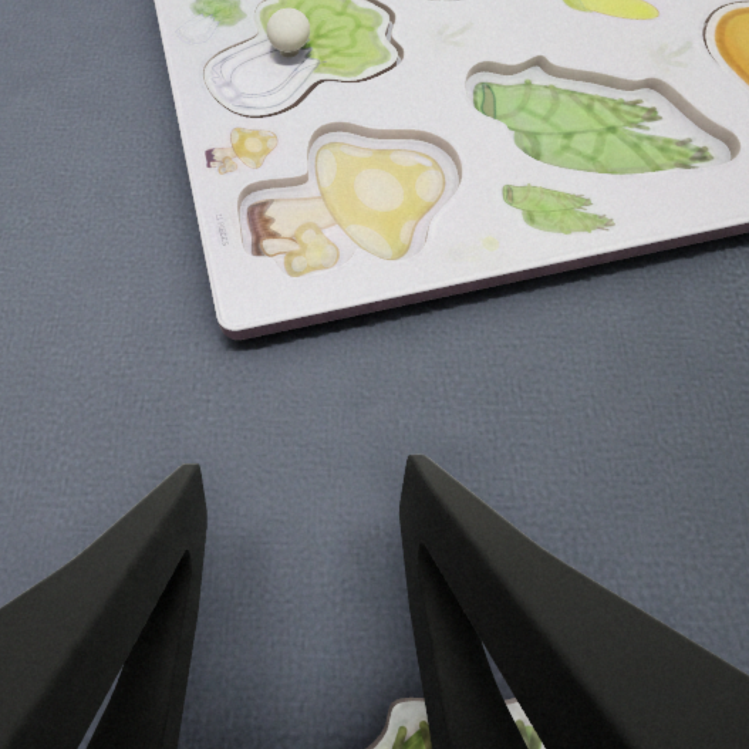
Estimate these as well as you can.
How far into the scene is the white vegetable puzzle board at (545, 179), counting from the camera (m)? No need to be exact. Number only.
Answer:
0.15
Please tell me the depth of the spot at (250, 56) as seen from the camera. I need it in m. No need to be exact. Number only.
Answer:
0.17
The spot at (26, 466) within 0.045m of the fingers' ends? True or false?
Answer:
false
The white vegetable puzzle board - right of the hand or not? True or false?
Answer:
true
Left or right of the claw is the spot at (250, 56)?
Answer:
left
